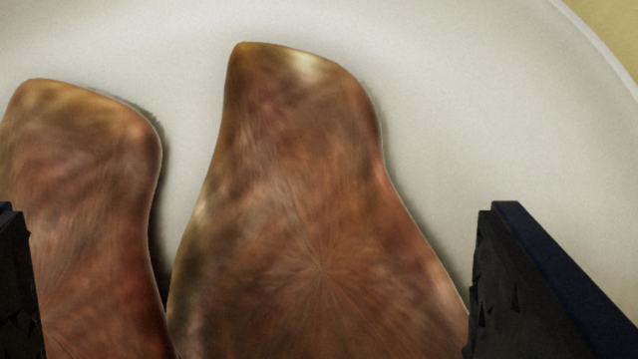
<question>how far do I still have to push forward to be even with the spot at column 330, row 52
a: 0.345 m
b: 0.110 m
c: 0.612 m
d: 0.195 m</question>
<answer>b</answer>
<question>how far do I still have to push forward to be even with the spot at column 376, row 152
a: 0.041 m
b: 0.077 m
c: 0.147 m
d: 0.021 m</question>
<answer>b</answer>
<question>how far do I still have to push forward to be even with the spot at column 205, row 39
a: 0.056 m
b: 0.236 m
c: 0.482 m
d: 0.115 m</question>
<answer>d</answer>
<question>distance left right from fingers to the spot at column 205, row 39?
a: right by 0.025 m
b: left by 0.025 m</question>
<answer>b</answer>
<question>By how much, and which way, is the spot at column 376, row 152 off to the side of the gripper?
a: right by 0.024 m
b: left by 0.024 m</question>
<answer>a</answer>
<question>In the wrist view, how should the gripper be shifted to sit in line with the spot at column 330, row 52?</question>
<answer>right by 0.013 m and up by 0.018 m</answer>
